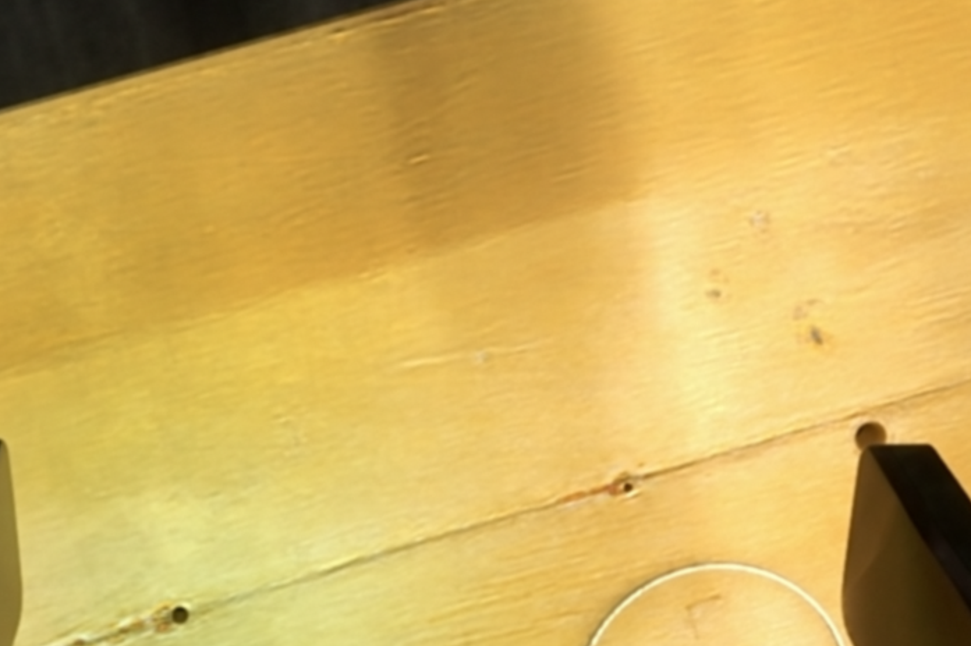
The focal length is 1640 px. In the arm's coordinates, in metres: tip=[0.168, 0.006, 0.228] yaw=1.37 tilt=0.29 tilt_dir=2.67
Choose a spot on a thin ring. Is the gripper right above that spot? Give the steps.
Thin ring: at (656, 581)
Spot straight below the gripper: (293, 186)
Error right in the picture ~ 0.100 m
Error up in the picture ~ -0.109 m
Picture right, in the arm's axes = (cos(yaw), sin(yaw)) = (cos(1.37), sin(1.37)) = (0.199, 0.980)
Picture up, in the arm's axes = (-sin(yaw), cos(yaw)) = (-0.980, 0.199)
Move = error right * picture right + error up * picture up = 0.100 * (0.199, 0.980) + (-0.109) * (-0.980, 0.199) = (0.127, 0.076) m
Goal = tip + move = (0.168, 0.006) + (0.127, 0.076) = (0.295, 0.082) m
Distance to move = sqrt(0.127**2 + 0.076**2) = 0.148 m
Lined up (within 0.02 m)? 0.148 >= 0.02, so no
